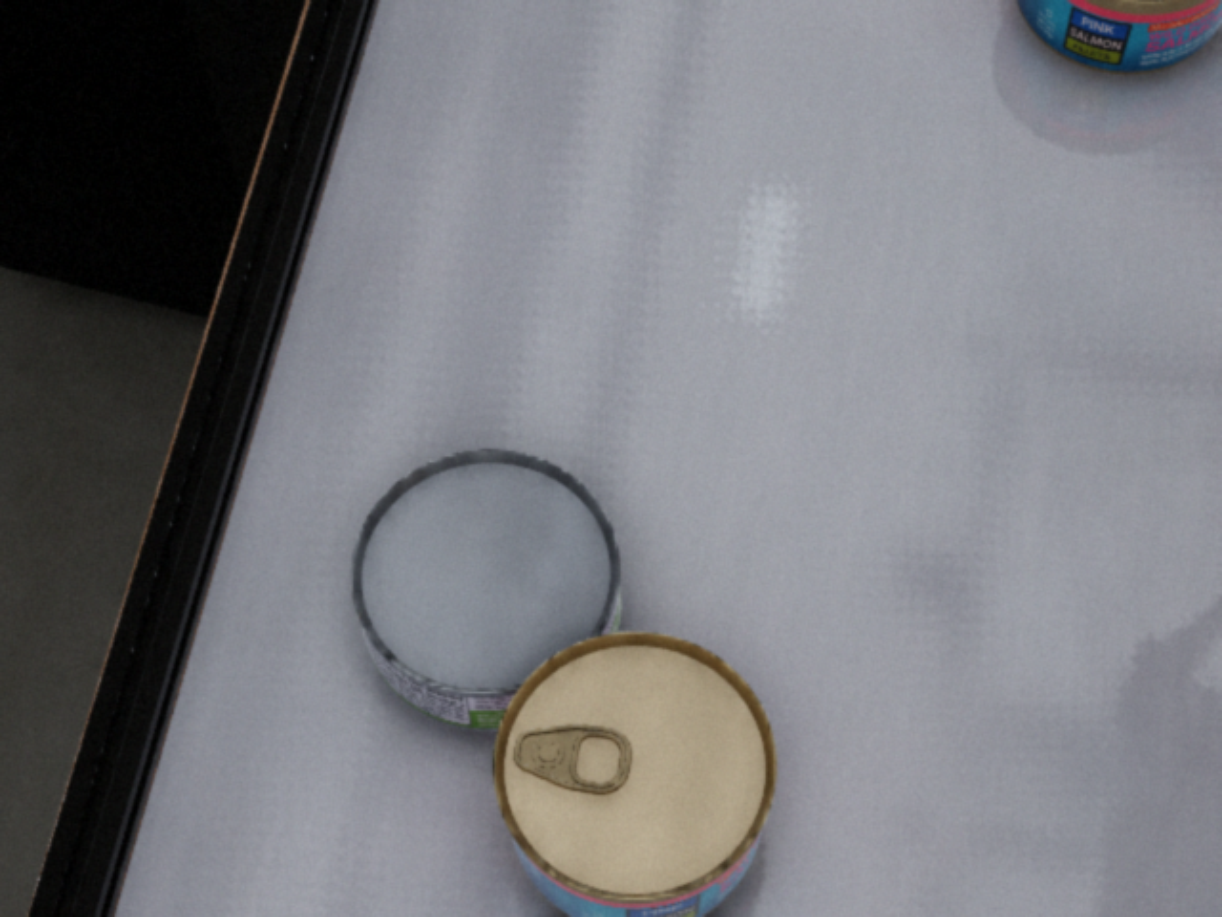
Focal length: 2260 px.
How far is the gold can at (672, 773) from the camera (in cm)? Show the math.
Actual span ≈ 8.5 cm
Endpoints: (492, 773), (777, 773)
Apparent span = 777 - 492 = 285 px
Distance from the camera = focal length × actual span / apparent span = 2260 × 8.5 / 285 = 67.4 cm
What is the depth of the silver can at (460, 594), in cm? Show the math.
Actual span ≈ 8.8 cm
Endpoints: (374, 666), (587, 490)
Apparent span = √((587 - 374)² + (666 - 490)²) = 276 px
Distance from the camera = focal length × actual span / apparent span = 2260 × 8.8 / 276 = 72.1 cm
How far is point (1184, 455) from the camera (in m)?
0.766
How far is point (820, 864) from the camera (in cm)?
70.2
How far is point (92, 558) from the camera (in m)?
1.675
